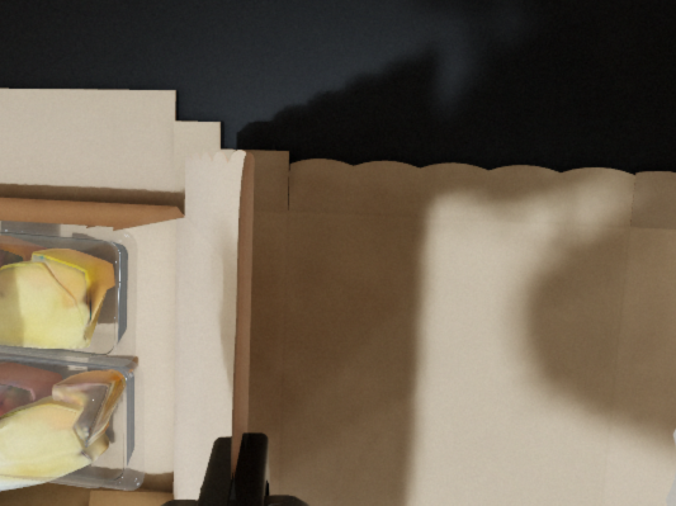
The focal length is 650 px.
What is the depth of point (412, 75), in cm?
41.2
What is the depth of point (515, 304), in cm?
41.4
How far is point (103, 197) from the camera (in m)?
0.463
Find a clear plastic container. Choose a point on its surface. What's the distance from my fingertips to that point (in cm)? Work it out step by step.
Where the fingertips would meet: at (243, 473), depth: about 16.1 cm
Clear plastic container: at (19, 444), depth: about 43.6 cm
Forward = object depth - fingertip depth = 43.6 - 16.1 = 27.5 cm
Right of the fingertips: about -17.1 cm
Down from the fingertips: about 7.4 cm
Straight-line distance = sqrt(forward^2 + right^2 + down^2) = sqrt(27.5^2 + (-17.1)^2 + 7.4^2) = 33.2 cm
